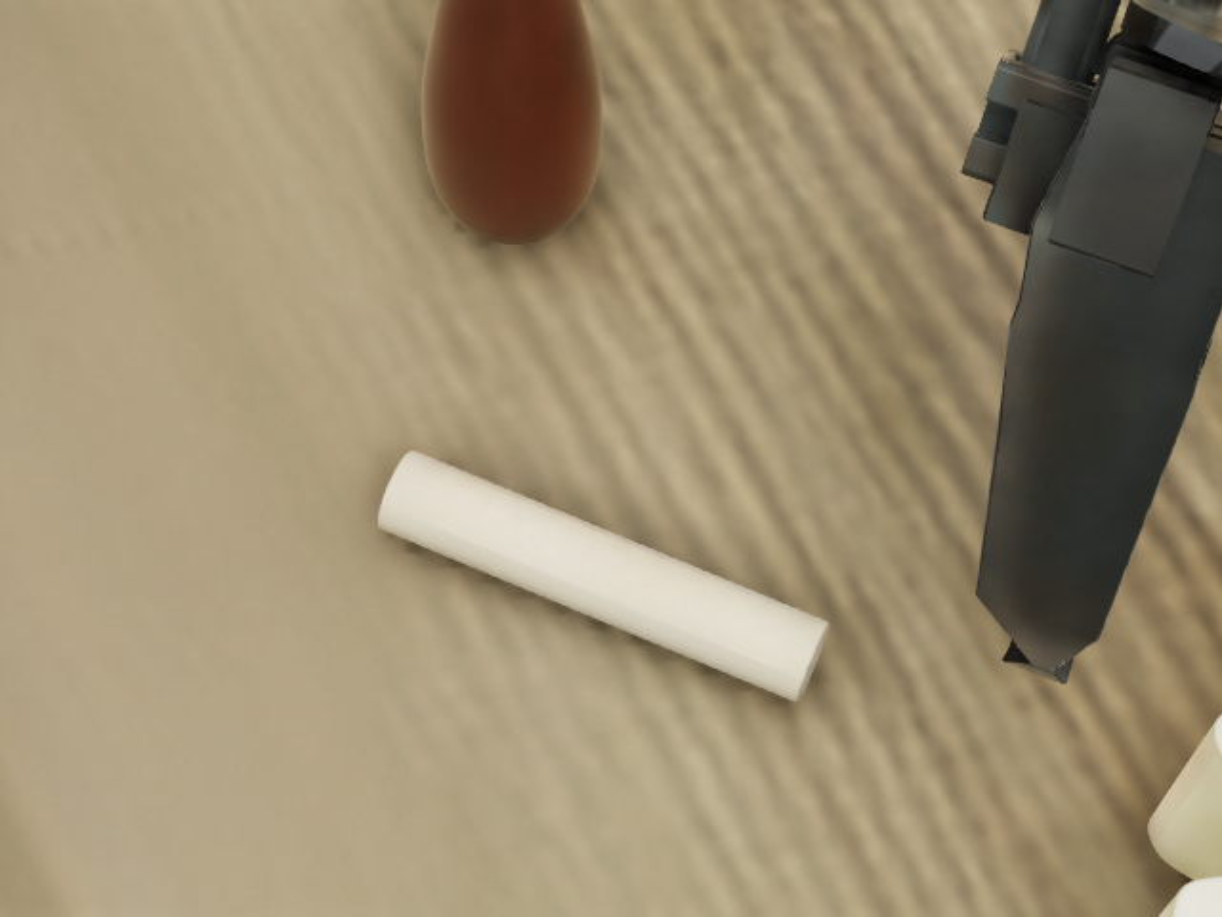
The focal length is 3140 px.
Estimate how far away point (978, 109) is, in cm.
35.5
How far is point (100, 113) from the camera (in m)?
0.349
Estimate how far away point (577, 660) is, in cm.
32.6
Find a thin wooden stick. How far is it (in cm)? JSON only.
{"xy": [548, 556], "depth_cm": 32.1}
